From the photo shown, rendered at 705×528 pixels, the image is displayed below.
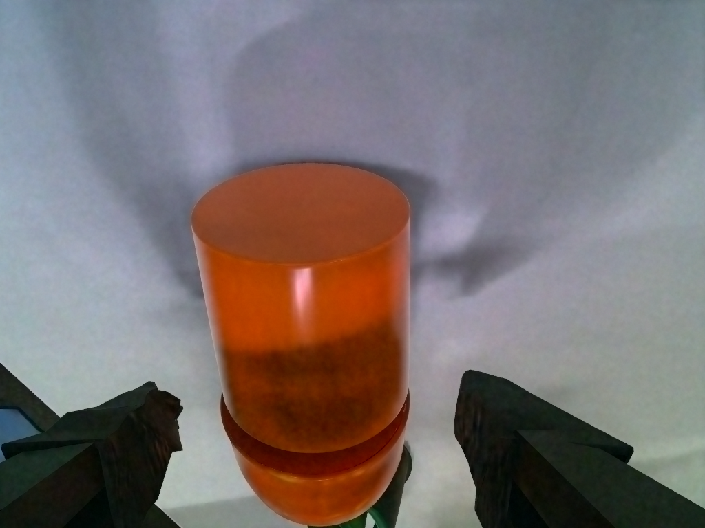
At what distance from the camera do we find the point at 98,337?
0.12 metres

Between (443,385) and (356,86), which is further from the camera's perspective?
(443,385)

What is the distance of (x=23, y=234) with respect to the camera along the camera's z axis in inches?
4.18

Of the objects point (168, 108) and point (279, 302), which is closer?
point (279, 302)

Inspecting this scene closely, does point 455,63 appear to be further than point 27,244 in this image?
No

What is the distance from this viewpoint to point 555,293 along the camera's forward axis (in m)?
0.12

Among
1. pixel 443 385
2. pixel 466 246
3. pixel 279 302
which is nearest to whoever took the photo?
pixel 279 302

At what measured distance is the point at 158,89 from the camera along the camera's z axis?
0.289 feet

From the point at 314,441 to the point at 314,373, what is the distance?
0.052 feet

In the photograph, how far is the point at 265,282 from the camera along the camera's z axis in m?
0.07

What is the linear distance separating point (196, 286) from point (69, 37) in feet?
0.18

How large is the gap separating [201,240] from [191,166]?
34mm

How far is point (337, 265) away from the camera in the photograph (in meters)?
0.06

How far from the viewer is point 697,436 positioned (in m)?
0.15

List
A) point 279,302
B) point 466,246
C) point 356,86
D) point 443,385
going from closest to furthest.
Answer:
point 279,302 → point 356,86 → point 466,246 → point 443,385

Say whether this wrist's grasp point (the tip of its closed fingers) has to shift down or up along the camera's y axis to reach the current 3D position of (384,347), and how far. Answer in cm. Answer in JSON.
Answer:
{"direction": "up", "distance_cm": 1.7}

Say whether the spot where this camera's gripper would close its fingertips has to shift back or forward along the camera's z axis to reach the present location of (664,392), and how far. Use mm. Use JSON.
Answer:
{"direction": "forward", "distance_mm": 33}

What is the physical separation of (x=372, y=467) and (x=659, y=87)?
0.09 m

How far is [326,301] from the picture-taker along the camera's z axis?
2.62 inches

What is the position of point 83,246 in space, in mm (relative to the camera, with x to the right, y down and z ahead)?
(-60, -4, 108)

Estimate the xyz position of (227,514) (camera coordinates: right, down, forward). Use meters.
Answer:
(-0.046, 0.092, 0.176)

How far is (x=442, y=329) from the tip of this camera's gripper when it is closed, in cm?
3.8

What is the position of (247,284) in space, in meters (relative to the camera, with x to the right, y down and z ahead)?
(-0.014, 0.003, 0.066)

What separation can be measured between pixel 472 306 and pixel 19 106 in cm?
10.4

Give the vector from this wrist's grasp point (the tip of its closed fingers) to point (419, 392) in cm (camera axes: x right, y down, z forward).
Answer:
(2.6, 0.6, 3.3)

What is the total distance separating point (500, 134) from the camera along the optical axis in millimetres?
93

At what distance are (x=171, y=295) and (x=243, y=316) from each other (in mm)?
54
